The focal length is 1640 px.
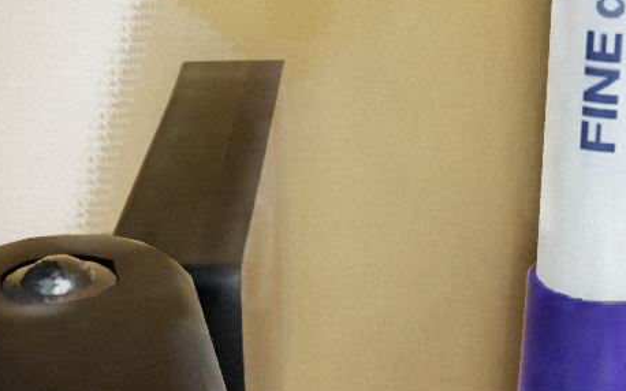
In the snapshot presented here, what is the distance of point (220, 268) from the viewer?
8.1 cm

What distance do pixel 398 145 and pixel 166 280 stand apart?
0.282ft

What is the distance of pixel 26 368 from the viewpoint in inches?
2.58

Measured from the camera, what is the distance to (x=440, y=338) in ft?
0.541

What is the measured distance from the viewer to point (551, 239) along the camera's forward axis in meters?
0.149

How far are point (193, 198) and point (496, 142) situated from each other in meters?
0.071

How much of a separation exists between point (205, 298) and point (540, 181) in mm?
82

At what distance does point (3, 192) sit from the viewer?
0.528 ft

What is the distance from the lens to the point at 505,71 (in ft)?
0.505

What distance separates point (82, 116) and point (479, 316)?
0.143ft

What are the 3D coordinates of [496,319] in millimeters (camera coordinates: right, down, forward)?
(18, 12, 164)

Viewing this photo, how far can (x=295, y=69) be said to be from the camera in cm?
15.5

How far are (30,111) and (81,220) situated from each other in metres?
0.012

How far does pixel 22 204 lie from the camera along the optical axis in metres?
0.161

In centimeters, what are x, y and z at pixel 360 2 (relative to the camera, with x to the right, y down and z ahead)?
(0.4, -1.8, 15.2)

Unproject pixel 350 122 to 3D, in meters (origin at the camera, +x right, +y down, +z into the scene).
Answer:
(0.004, -0.007, 0.157)

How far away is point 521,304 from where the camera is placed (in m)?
0.163
